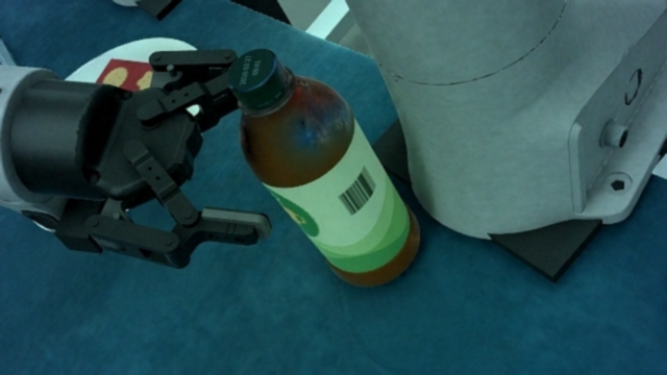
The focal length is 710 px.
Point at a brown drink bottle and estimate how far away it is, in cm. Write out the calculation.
Pixel: (375, 241)
Edge pixels: (286, 210), (372, 149)
Span in pixels = sqrt((372 - 286)^2 + (210 - 149)^2) = 105 px
Real span: about 6.1 cm
Distance = focal length * real span / span in pixels = 710 * 6.1 / 105 = 41.2 cm
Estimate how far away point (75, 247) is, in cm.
50.0
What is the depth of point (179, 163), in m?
0.43
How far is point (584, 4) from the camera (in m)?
0.39
